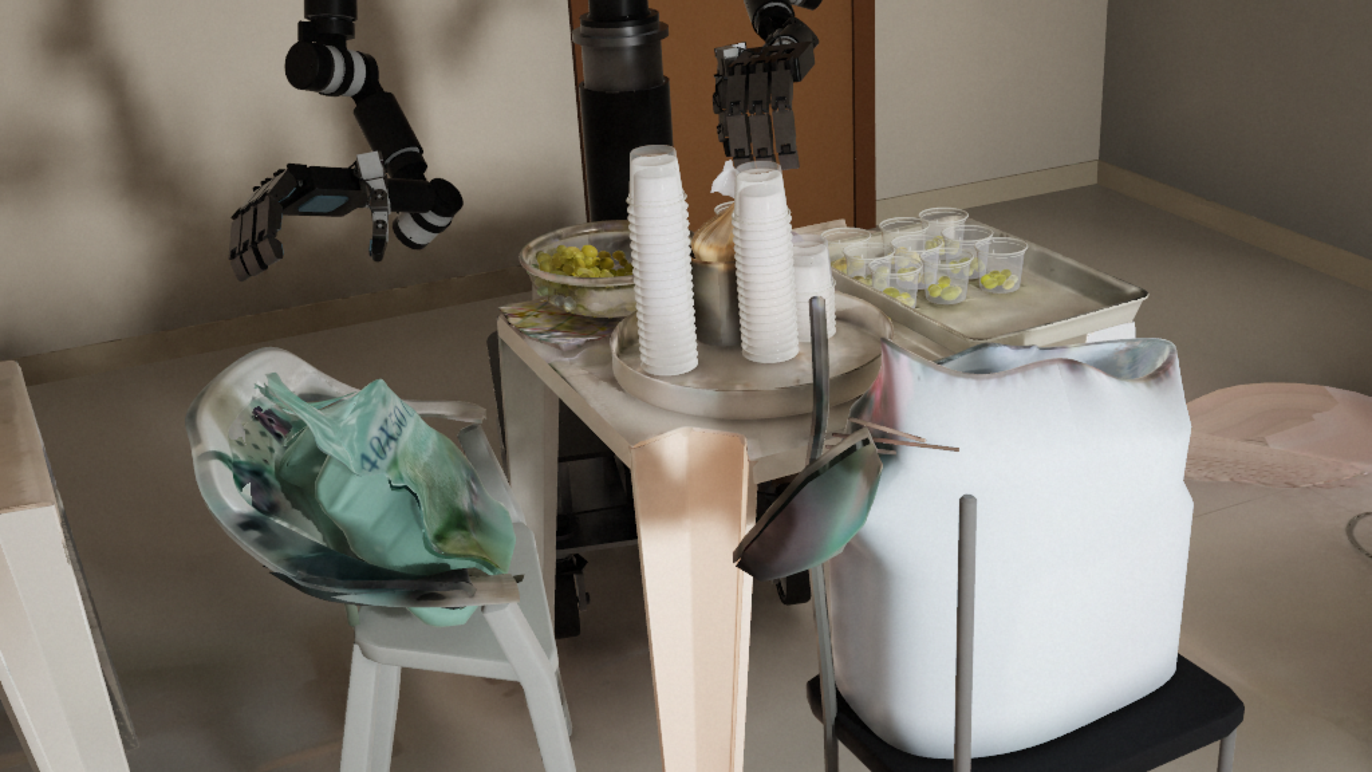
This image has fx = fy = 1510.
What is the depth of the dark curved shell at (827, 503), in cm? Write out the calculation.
Physical span ~ 16.6 cm
Endpoints: (760, 581), (877, 447)
Apparent span = sqrt((877 - 760)**2 + (581 - 447)**2) = 178 px
Depth = focal length * physical span / apparent span = 1510 * 16.6 / 178 = 140.8 cm
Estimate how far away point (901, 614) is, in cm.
158.9
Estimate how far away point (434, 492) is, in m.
1.949
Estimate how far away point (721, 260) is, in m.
1.983
